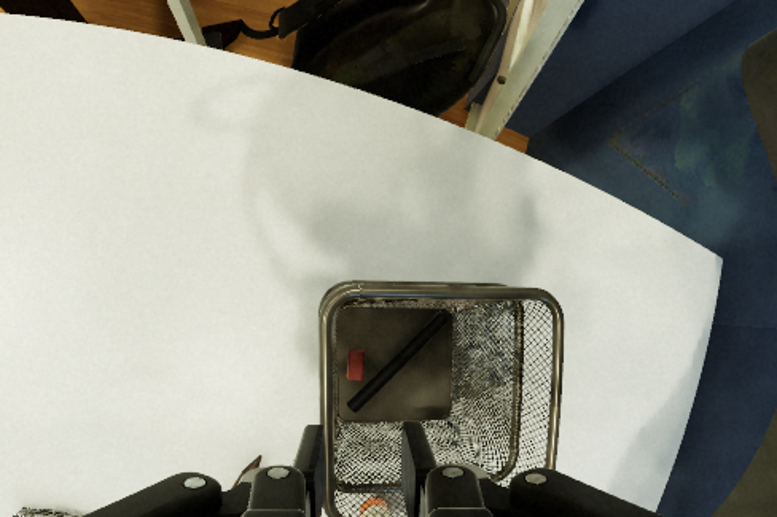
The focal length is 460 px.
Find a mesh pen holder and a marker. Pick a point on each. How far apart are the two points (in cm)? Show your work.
Mesh pen holder: at (384, 310), depth ≈ 27.5 cm
Marker: at (437, 325), depth ≈ 26.9 cm
Difference in the image plane ≈ 3.2 cm
Depth difference = 27.5 - 26.9 = 0.6 cm
Straight-line distance = sqrt(difference in the image plane^2 + depth difference^2) = sqrt(3.2^2 + 0.6^2) = 3.3 cm
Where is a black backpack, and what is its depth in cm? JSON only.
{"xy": [403, 48], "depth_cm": 67.2}
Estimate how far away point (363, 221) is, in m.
0.309
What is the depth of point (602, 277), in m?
0.329
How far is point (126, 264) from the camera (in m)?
0.290
